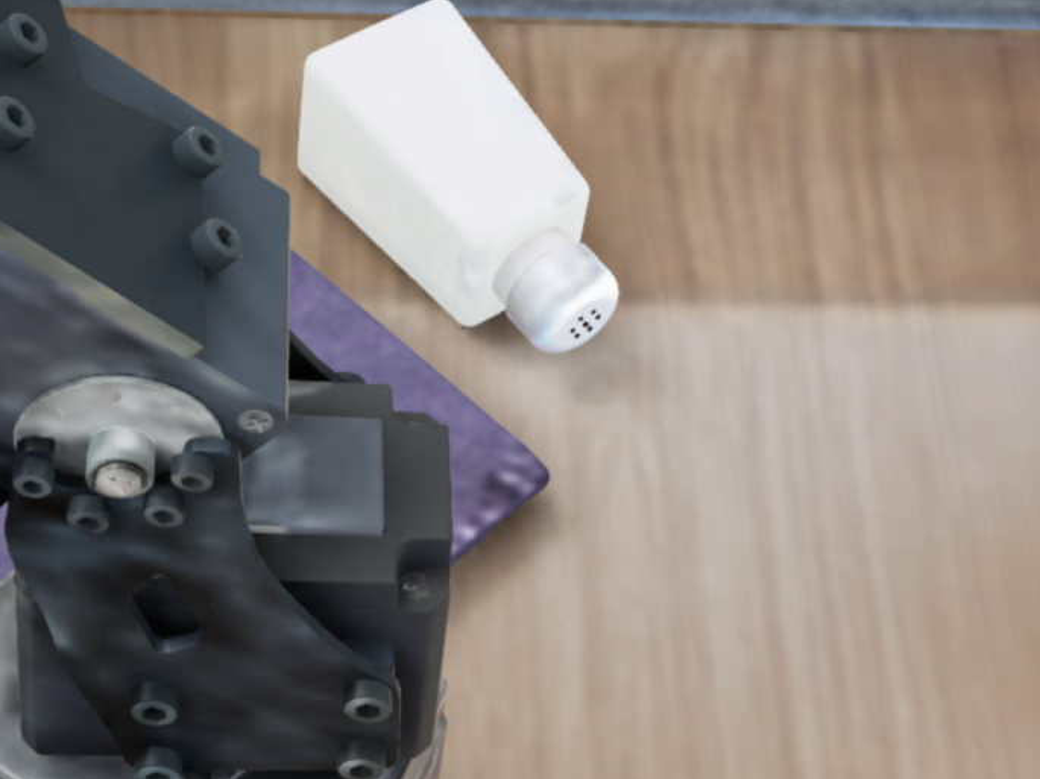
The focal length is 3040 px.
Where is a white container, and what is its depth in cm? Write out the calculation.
Position in the image: (457, 154)
Opposite edges: (340, 39), (573, 348)
Span in the image = sqrt((573 - 340)^2 + (348 - 39)^2) = 387 px
True span ≈ 7.9 cm
Depth = focal length * true span / span in the image = 3040 * 7.9 / 387 = 62.1 cm
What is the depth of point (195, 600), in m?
0.318
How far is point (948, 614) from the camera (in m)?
0.585
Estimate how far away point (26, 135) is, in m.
0.284
